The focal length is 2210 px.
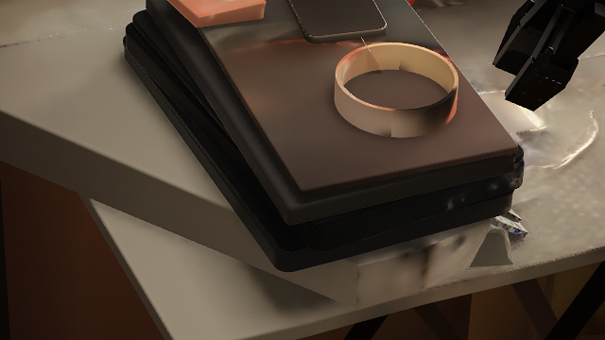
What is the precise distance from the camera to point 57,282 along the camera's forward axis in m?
2.507

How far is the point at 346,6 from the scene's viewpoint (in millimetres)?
1894

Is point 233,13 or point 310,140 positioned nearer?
point 310,140

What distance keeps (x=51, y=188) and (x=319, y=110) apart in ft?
2.366

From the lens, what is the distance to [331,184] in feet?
5.583

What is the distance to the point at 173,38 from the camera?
1900 mm

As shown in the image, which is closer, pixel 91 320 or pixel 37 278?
pixel 91 320

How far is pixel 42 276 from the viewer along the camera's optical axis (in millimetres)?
2568

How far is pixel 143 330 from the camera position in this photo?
2452 millimetres

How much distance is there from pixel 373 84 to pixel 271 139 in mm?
117

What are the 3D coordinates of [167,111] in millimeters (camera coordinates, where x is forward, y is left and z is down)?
(1914, 117, -50)

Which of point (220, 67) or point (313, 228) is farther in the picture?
point (220, 67)

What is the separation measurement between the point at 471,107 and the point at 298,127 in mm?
146

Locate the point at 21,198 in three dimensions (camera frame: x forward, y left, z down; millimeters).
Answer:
(2582, 328, 34)

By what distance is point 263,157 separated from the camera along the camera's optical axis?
175.1 cm

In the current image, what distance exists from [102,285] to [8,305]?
407 mm

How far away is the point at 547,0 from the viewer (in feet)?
5.345
